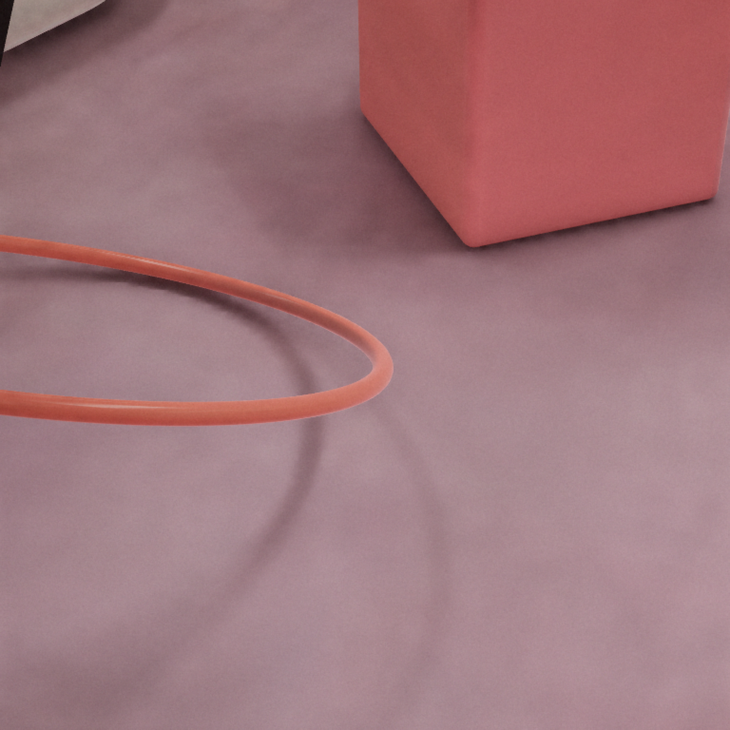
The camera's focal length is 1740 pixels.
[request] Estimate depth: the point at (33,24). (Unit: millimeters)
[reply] 470
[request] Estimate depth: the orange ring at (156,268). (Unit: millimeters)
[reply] 397
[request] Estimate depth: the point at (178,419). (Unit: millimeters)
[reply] 272
